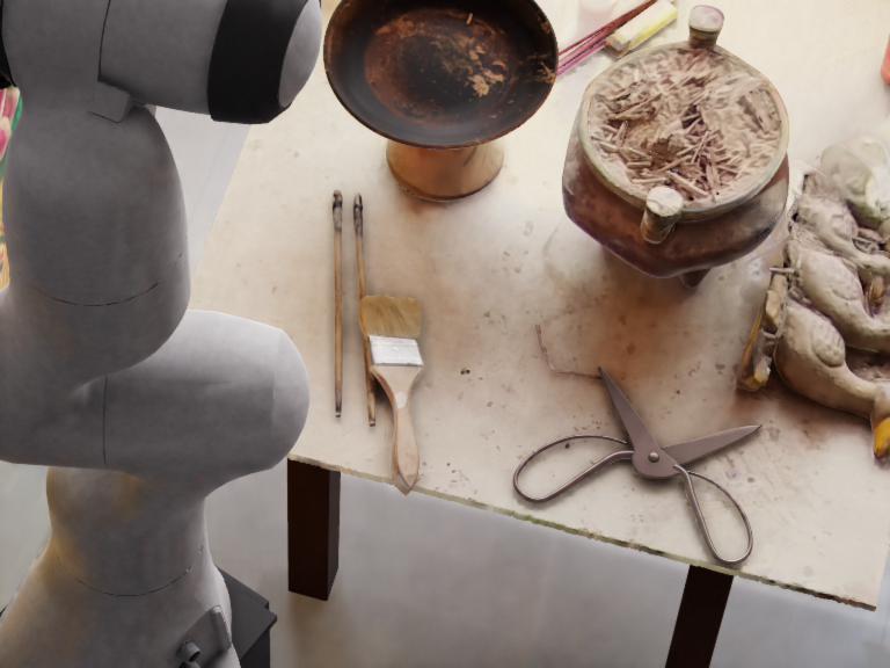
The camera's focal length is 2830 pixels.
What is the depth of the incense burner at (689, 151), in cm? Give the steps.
Physical span ~ 19.2 cm
Edge pixels: (581, 229), (777, 90)
Span in pixels = sqrt((777 - 581)**2 + (229 - 90)**2) = 240 px
Distance = focal length * physical span / span in pixels = 2830 * 19.2 / 240 = 226.4 cm
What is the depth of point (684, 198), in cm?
220.1
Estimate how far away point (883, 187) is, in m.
2.389
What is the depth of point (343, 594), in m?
2.735
